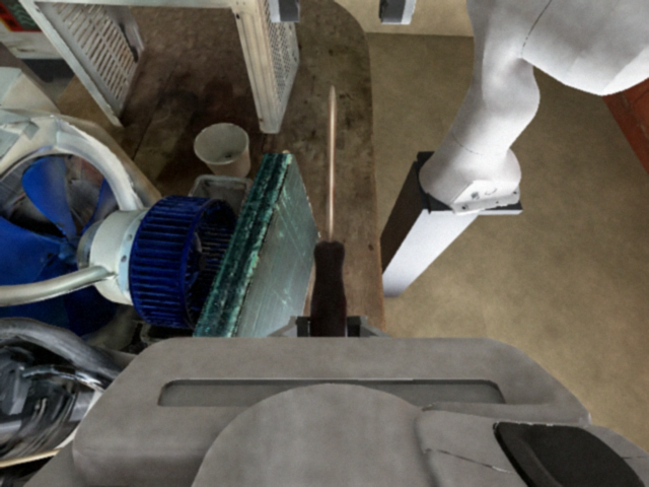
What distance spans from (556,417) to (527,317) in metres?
1.527

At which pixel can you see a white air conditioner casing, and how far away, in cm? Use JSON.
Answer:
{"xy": [255, 25], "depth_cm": 50.0}

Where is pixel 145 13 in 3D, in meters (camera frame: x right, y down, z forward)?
(-0.609, -0.782, 0.945)

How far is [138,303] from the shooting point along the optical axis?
31.8 centimetres

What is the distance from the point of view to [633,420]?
3.708 feet

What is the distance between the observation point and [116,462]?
0.294 ft

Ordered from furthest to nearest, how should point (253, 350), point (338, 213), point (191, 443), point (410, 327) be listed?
point (410, 327) → point (338, 213) → point (253, 350) → point (191, 443)

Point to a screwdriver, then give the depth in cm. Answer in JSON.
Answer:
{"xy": [331, 286], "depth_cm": 18.4}

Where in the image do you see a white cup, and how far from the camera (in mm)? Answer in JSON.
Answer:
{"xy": [220, 143], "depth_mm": 651}

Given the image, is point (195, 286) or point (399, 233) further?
point (399, 233)

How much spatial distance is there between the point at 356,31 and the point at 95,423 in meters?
1.138

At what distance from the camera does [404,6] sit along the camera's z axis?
0.448 ft

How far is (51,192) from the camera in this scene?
13.35 inches

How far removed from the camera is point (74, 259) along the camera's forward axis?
387 millimetres

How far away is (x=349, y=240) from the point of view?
1.923 feet

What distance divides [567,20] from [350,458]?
0.469m

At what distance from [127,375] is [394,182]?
5.413 feet

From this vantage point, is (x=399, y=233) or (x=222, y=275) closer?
(x=222, y=275)

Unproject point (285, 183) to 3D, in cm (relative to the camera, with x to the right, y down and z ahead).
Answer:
(-4.7, -7.2, 33.2)

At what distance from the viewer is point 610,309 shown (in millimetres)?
1328
